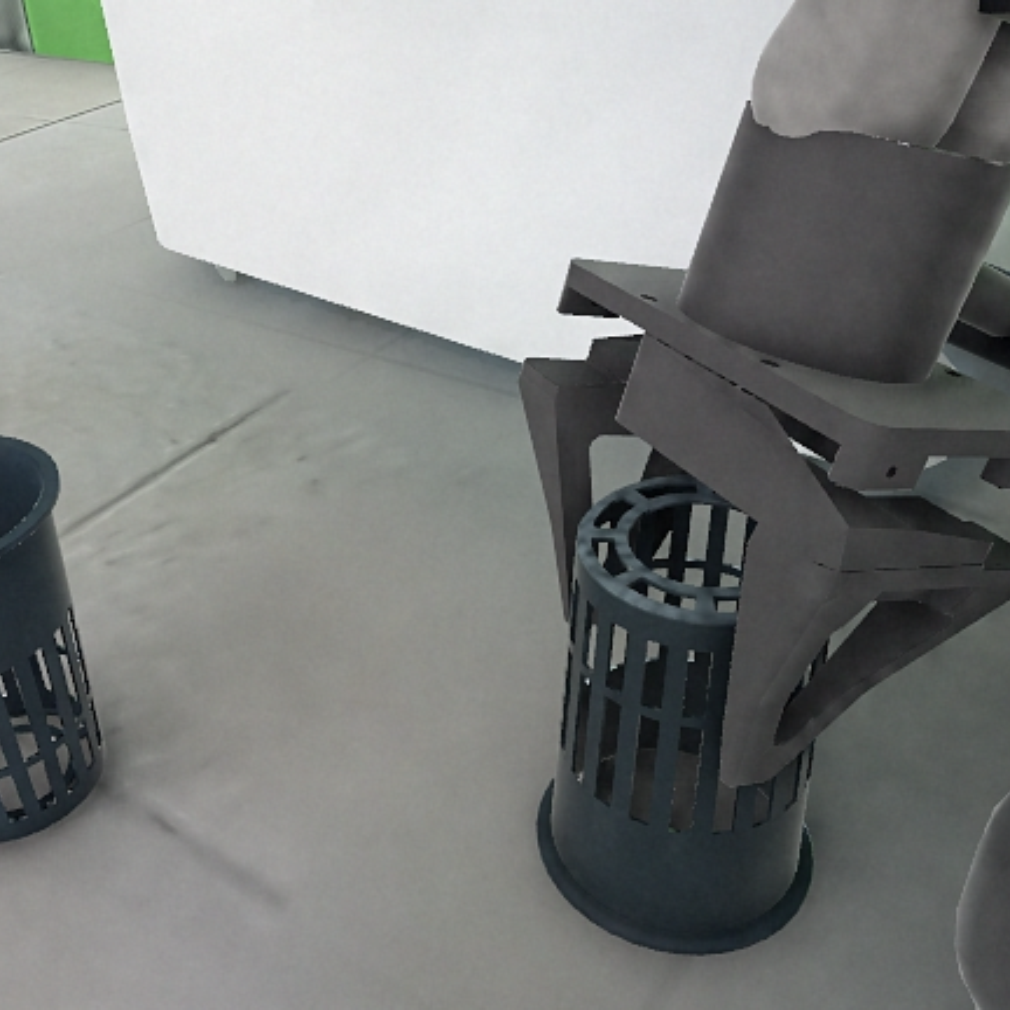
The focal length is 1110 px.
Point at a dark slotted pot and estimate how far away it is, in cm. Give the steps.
Position in the image: (627, 868)
Endpoints: (672, 953), (681, 474)
Span in pixels = √((681 - 672)² + (953 - 474)²) = 479 px
Actual span ≈ 13.1 cm
Distance = focal length · actual span / span in pixels = 1110 · 13.1 / 479 = 30.4 cm
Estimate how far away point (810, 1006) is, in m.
0.285
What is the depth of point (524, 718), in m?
0.379
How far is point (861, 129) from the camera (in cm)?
21.0
